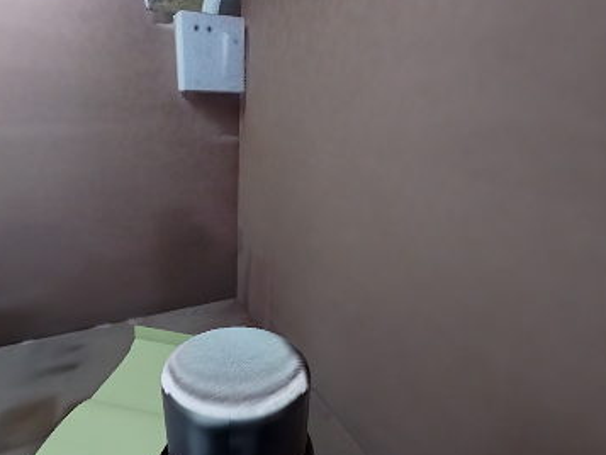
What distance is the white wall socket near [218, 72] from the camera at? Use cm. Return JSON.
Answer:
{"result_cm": 47.7}
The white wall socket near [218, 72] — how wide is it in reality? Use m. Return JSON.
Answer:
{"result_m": 0.089}
